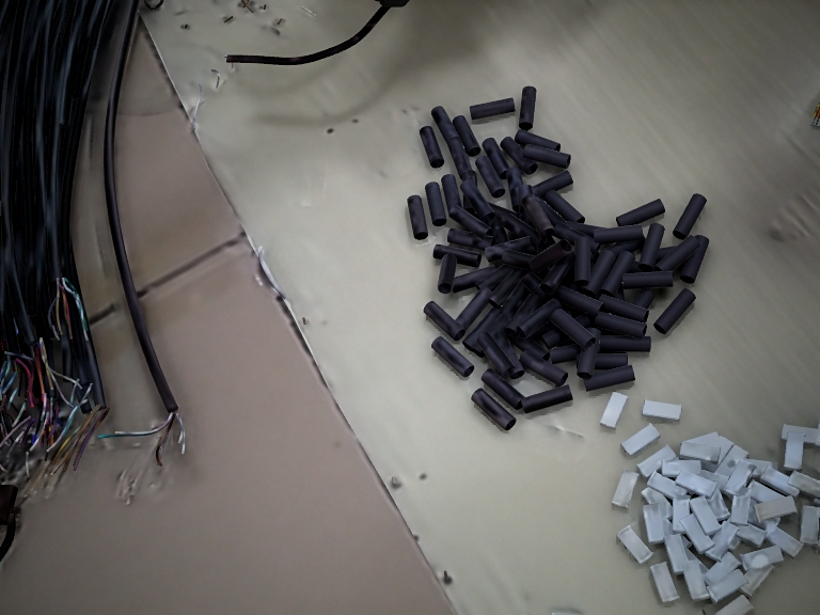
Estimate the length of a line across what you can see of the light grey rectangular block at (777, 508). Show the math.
Physical size ≈ 1.5 cm
Endpoints: (754, 514), (795, 504)
Size in the image = √((795 − 754)² + (514 − 504)²) = 42 px
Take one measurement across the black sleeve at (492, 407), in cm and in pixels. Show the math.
Physical size ≈ 2.1 cm
Endpoints: (474, 391), (513, 426)
Size in the image = √((513 − 474)² + (426 − 391)²) = 52 px
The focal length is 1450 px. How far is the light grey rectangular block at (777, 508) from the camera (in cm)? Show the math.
Distance from the camera = focal length × physical size / size in the image = 1450 × 1.5 / 42 = 51.8 cm
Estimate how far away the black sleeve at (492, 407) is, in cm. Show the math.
Distance from the camera = focal length × physical size / size in the image = 1450 × 2.1 / 52 = 58.6 cm
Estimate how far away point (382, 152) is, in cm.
67.0
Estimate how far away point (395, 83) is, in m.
0.69
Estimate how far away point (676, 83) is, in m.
0.65
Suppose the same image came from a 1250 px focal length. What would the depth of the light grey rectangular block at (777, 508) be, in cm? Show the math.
Distance from the camera = focal length × physical size / size in the image = 1250 × 1.5 / 42 = 44.6 cm
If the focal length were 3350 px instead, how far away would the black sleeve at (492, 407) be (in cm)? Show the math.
Distance from the camera = focal length × physical size / size in the image = 3350 × 2.1 / 52 = 135.3 cm
